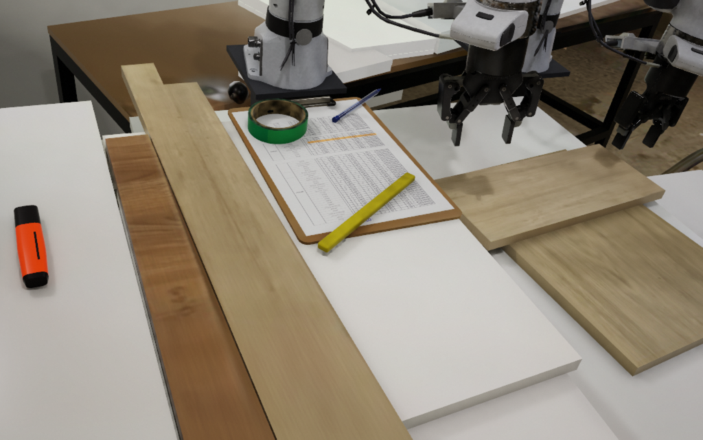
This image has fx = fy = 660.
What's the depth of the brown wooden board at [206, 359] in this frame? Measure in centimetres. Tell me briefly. 60.7 cm or so.
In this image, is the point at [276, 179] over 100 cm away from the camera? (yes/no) No.
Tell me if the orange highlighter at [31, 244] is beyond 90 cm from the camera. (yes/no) No.
